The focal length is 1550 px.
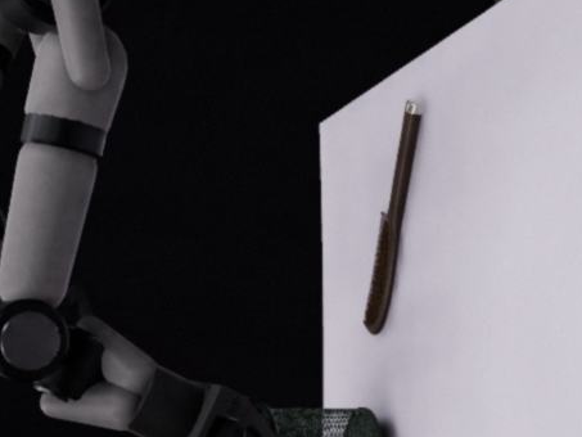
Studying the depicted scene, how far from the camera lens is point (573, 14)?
1083 millimetres

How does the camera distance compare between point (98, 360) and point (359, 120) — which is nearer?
point (98, 360)

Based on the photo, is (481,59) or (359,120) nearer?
(481,59)

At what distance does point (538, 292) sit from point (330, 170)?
17.65 inches

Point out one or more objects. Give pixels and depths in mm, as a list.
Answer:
- brown comb (406, 161): 1320 mm

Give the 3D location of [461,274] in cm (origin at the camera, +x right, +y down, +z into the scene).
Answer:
(13.5, 4.4, 122.1)

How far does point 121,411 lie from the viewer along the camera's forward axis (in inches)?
47.65

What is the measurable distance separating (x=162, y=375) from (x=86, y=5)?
29.2cm

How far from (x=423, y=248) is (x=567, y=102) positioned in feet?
0.83

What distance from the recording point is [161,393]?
3.978ft

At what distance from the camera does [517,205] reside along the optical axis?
3.743ft

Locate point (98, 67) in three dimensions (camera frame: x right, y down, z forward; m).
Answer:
(-0.146, -0.114, 1.183)

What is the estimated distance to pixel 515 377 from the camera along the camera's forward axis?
112.2 centimetres

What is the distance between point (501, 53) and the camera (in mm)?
1184

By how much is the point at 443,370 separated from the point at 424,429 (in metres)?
0.06

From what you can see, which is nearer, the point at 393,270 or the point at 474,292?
the point at 474,292

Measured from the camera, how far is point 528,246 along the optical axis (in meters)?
1.12

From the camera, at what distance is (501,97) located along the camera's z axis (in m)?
1.18
